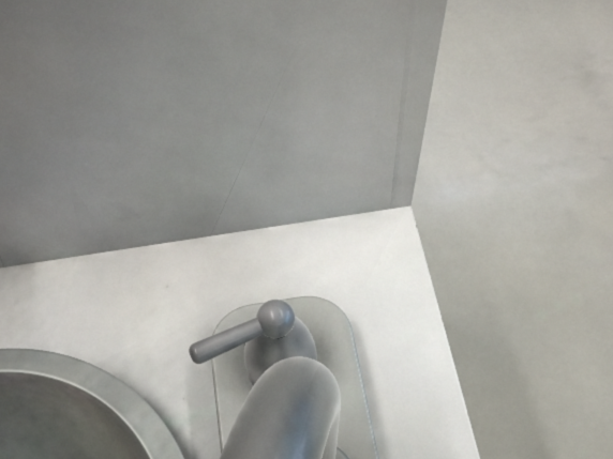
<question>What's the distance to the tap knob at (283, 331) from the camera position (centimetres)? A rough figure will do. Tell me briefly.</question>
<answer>Around 27 centimetres.</answer>
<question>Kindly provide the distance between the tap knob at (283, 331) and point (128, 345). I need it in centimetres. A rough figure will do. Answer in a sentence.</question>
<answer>It comes to 10 centimetres.</answer>
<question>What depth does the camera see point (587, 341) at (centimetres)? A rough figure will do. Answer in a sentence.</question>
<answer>That's 81 centimetres.</answer>
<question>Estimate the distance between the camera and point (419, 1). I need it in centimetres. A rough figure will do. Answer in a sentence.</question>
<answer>It's roughly 26 centimetres from the lens.</answer>
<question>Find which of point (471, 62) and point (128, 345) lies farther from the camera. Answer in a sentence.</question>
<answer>Point (471, 62) sits farther back.</answer>
